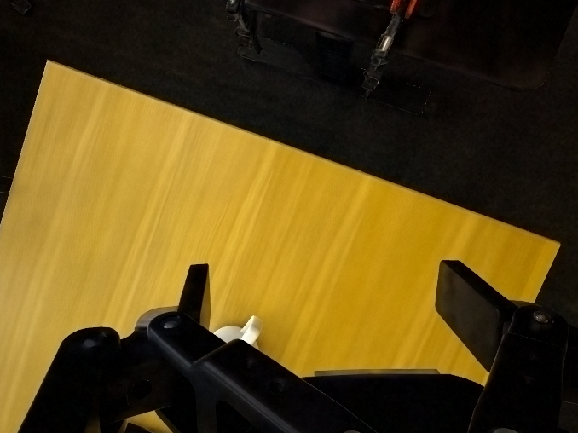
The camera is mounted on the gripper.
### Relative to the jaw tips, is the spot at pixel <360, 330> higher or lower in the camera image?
In the camera image, the spot at pixel <360, 330> appears lower than the jaw tips.

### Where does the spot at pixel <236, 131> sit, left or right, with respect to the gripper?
The answer is left.

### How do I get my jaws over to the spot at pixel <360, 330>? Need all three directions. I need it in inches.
The spot at pixel <360, 330> is 5.3in to the right, 9.9in down and 13.2in forward.

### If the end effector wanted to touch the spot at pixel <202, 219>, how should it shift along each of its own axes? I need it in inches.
In the end effector's own frame, reaching the spot at pixel <202, 219> takes a move of 3.4in to the left, 4.4in down and 16.1in forward.

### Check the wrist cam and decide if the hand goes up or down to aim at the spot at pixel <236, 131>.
Shift up.

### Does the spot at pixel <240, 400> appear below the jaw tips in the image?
Yes.

